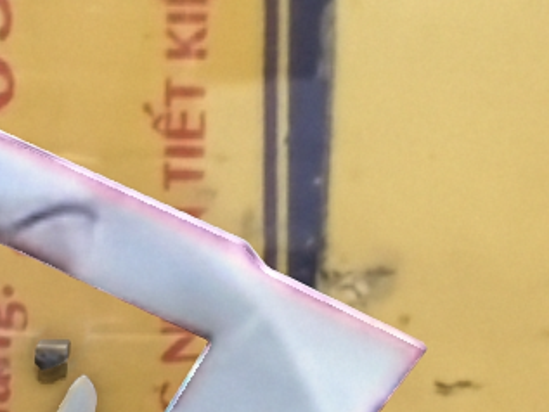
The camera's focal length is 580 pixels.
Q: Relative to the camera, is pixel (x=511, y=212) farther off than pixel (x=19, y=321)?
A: yes
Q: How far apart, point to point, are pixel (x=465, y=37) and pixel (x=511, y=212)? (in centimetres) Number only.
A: 7.0
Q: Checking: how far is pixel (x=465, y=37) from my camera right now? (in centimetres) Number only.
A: 23.6
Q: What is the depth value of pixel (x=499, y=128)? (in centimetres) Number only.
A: 24.3
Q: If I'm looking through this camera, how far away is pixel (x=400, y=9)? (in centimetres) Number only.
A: 23.1
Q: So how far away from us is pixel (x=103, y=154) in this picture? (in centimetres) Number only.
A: 21.3
